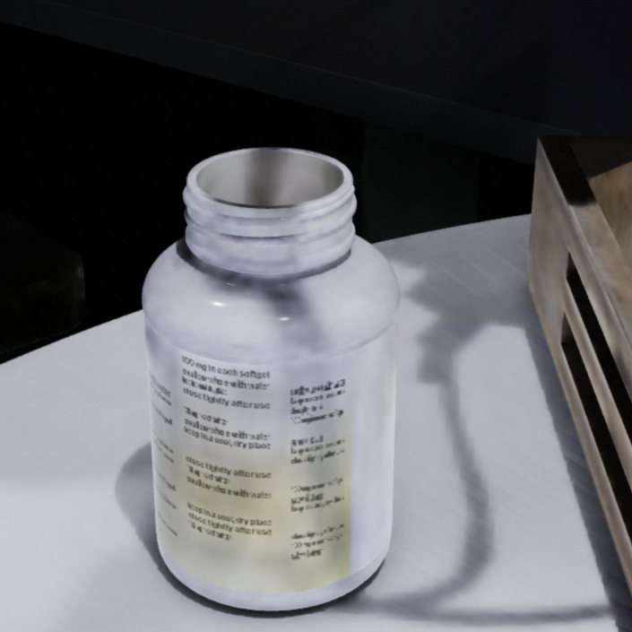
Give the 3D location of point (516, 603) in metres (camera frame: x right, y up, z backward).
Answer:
(0.046, -0.066, -0.333)

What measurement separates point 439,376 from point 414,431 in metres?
0.032

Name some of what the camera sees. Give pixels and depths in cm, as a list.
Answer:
- bottle (296, 461): 30.8 cm

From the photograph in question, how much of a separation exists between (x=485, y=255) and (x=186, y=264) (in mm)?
208

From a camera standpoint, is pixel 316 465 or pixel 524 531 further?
pixel 524 531

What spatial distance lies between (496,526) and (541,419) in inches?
2.11

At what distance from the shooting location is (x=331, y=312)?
29.8 centimetres

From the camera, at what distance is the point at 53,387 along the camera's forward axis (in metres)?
0.420

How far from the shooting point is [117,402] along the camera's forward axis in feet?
1.353

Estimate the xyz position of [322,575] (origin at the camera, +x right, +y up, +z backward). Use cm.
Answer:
(0.1, -5.8, -32.4)

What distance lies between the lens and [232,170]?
0.321 metres

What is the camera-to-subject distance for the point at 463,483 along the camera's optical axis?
0.376 m

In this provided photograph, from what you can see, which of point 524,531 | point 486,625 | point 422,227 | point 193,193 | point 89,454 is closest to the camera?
point 193,193

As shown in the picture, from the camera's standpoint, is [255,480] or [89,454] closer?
[255,480]

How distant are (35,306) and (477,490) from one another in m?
0.259

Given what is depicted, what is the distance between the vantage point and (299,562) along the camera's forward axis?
320 millimetres

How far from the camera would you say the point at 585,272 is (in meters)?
0.383

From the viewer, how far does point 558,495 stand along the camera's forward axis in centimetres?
37.2
